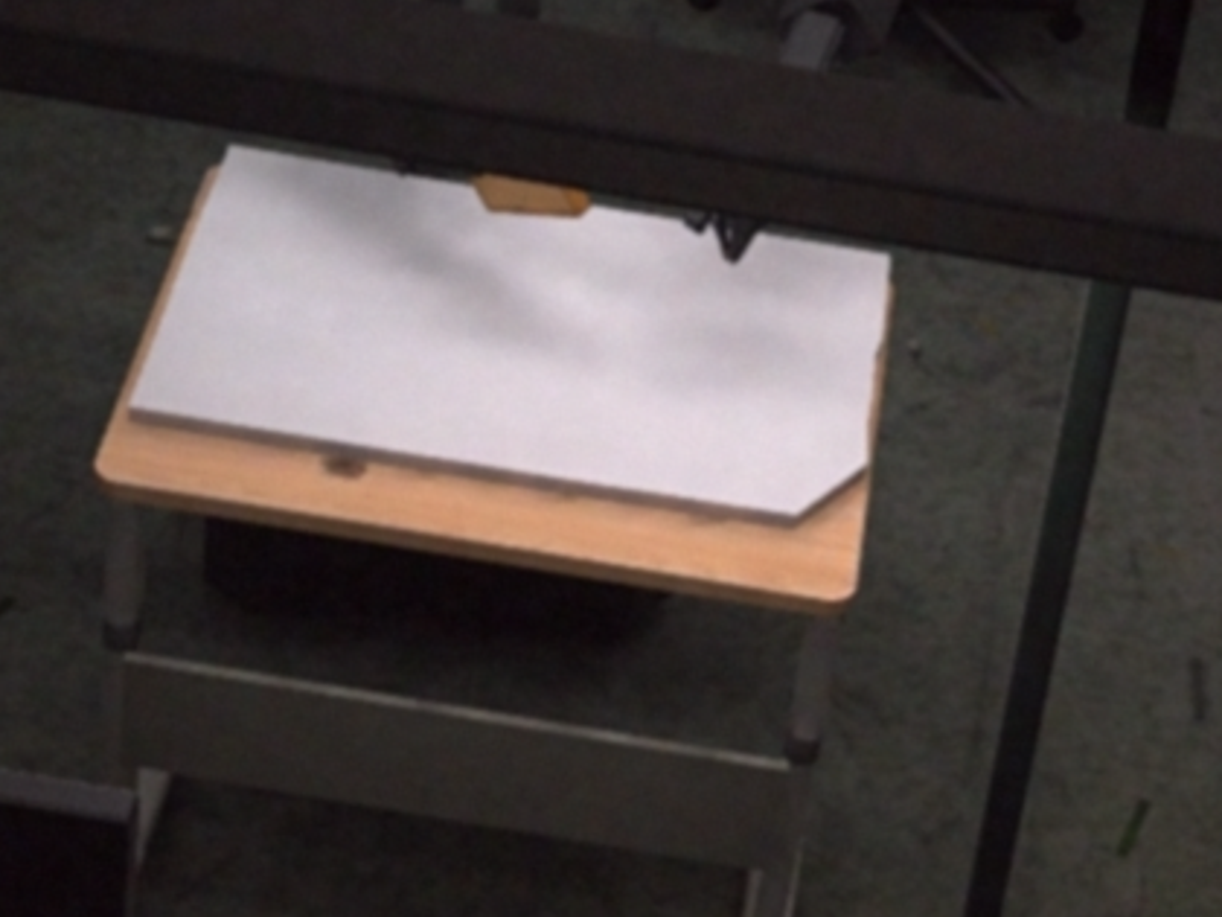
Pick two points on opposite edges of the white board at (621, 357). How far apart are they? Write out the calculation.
True size ≈ 78.1 cm
Endpoints: (174, 282), (872, 399)
Apparent size = √((872 − 174)² + (399 − 282)²) = 708 px
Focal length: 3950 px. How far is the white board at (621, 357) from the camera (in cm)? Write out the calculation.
Depth = focal length × true size / apparent size = 3950 × 78.1 / 708 = 435.7 cm
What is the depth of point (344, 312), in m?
4.359
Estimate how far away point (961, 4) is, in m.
6.261
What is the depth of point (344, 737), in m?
4.320
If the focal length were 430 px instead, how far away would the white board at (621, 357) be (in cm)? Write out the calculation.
Depth = focal length × true size / apparent size = 430 × 78.1 / 708 = 47.4 cm
